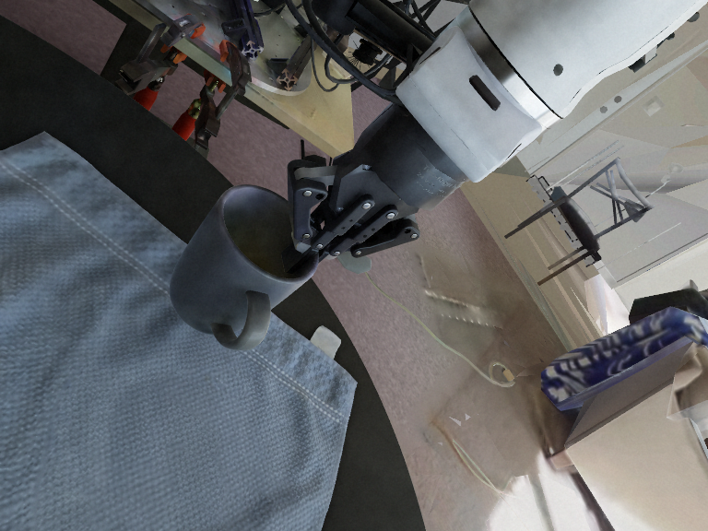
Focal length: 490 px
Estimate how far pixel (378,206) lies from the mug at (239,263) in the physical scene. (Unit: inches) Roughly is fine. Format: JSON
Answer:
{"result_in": 4}
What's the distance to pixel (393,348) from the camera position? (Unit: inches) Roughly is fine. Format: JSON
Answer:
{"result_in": 76}
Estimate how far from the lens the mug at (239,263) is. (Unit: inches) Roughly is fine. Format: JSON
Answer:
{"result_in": 13}
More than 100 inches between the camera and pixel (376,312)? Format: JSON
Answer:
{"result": false}
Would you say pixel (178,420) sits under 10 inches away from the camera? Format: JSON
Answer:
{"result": false}
